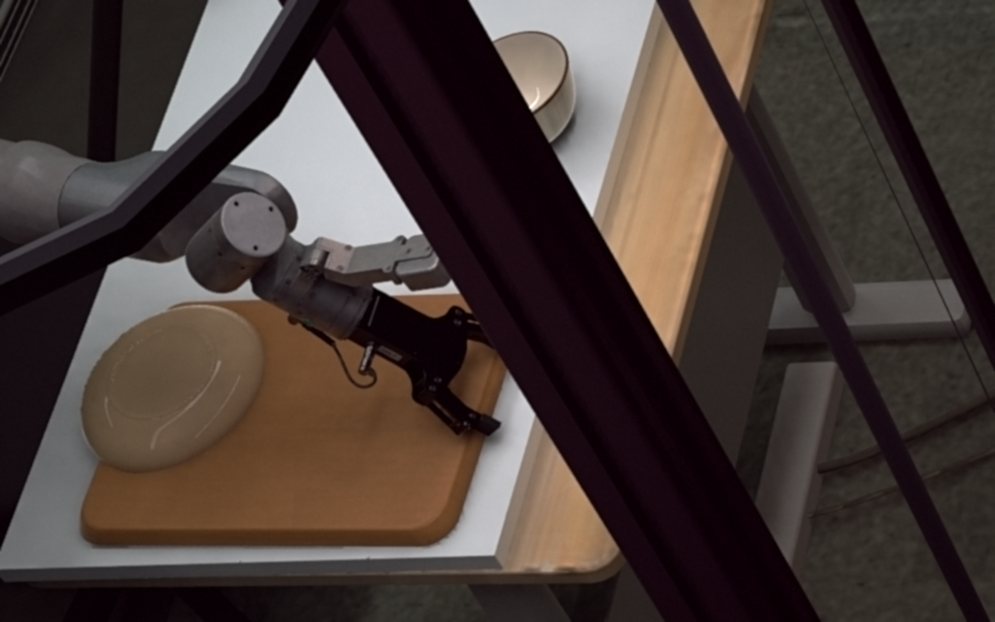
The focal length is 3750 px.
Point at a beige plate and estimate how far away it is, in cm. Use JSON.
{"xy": [139, 398], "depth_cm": 329.6}
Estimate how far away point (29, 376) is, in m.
3.767
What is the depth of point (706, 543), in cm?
171.8
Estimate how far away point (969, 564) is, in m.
3.722
